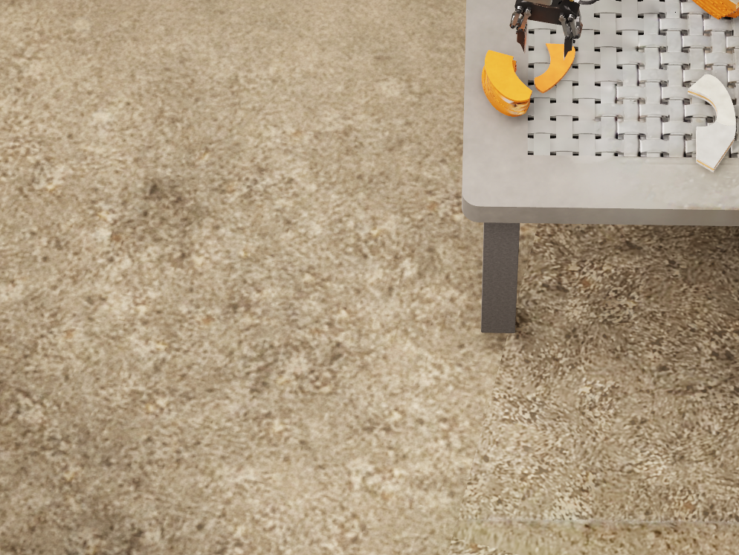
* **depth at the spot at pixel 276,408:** 464 centimetres
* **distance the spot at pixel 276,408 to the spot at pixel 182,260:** 32 centimetres
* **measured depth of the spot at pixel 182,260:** 480 centimetres
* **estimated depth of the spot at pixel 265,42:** 506 centimetres
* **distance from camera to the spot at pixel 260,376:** 467 centimetres
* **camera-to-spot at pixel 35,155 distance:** 493 centimetres
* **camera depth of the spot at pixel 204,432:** 462 centimetres
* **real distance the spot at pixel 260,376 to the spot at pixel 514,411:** 40 centimetres
